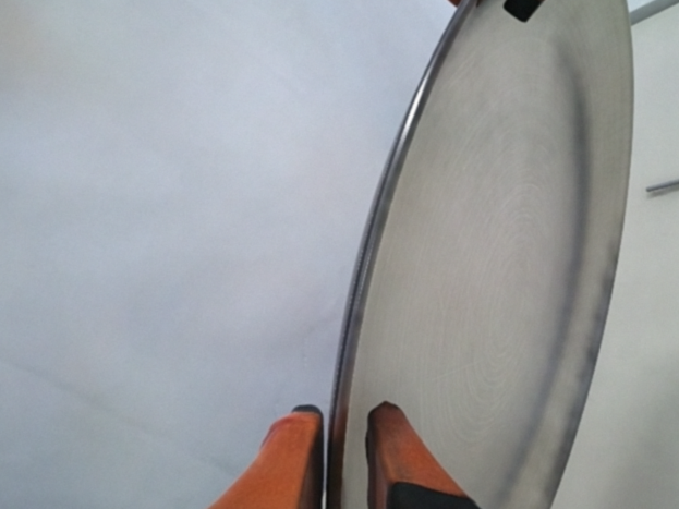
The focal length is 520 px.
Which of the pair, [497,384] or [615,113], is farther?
[615,113]

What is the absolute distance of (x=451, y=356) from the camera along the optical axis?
166 millimetres

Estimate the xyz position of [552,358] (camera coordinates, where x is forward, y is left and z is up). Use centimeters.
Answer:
(27.3, -11.4, -5.6)

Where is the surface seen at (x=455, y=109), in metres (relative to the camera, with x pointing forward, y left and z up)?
(0.138, -0.031, 0.039)

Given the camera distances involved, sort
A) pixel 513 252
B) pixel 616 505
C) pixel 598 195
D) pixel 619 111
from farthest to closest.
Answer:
pixel 616 505
pixel 598 195
pixel 619 111
pixel 513 252

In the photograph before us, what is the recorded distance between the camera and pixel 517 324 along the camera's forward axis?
0.214m

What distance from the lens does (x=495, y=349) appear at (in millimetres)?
198

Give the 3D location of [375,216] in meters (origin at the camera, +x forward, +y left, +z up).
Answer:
(0.091, -0.006, 0.007)

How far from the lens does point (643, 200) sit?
436 mm

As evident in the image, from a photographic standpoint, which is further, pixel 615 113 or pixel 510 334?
pixel 615 113

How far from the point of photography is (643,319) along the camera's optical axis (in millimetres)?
368

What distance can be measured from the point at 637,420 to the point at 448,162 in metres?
0.282

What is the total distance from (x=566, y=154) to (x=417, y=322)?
5.19 inches

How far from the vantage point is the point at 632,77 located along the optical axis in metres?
0.237

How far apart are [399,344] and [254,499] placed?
0.067 m

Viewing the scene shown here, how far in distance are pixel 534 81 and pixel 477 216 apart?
58 millimetres

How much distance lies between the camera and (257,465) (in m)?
0.087

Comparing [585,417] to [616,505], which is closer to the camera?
[616,505]

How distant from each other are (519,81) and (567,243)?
0.115 m

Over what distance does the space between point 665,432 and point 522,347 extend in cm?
16.3

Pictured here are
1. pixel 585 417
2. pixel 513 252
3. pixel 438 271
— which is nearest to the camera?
pixel 438 271

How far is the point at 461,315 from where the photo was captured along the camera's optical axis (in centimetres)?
16.6

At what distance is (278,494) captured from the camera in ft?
0.260
